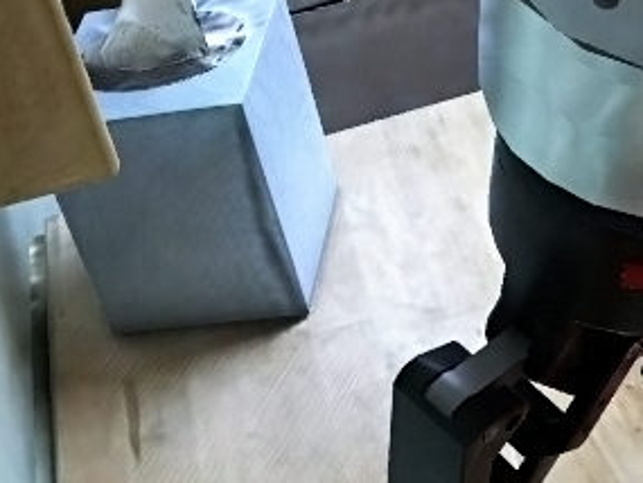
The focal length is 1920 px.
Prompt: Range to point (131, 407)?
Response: 978 millimetres

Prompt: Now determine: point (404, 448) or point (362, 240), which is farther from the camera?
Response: Point (362, 240)

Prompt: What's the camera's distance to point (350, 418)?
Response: 929 millimetres

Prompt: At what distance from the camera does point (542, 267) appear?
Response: 461 millimetres

